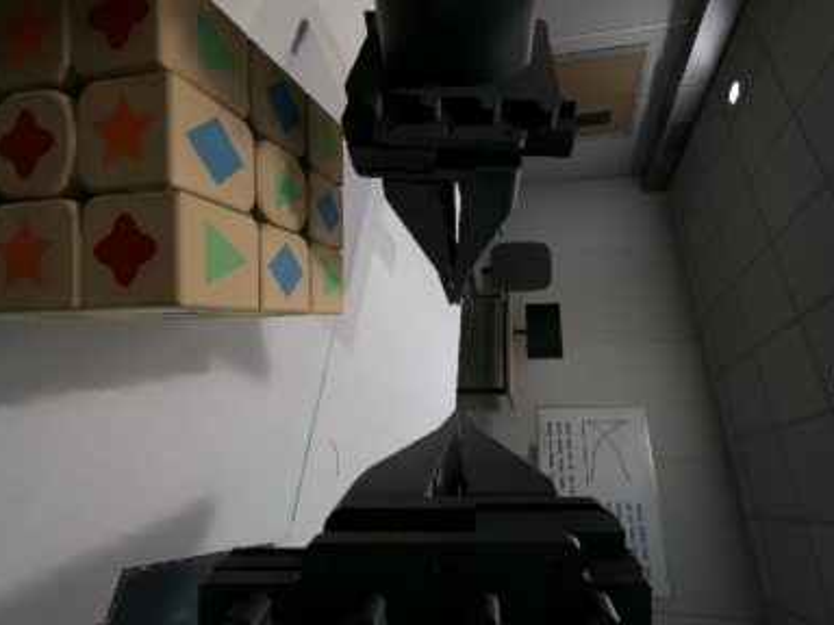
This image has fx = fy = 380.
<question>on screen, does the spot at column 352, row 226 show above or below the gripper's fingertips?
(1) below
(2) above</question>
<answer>(2)</answer>
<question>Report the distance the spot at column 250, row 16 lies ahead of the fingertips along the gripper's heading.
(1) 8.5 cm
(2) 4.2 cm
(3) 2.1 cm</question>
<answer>(1)</answer>
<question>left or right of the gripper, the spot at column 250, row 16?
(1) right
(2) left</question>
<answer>(2)</answer>
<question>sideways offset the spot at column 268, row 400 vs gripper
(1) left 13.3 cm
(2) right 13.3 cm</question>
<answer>(1)</answer>
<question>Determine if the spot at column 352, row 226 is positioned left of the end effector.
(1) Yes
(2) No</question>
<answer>(1)</answer>
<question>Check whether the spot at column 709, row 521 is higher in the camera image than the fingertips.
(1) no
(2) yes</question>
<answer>(1)</answer>
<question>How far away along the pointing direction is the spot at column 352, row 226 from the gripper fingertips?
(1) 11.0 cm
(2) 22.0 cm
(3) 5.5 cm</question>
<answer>(2)</answer>
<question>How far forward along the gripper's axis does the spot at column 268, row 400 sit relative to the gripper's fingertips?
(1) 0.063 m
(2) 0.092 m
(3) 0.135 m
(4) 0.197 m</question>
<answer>(2)</answer>
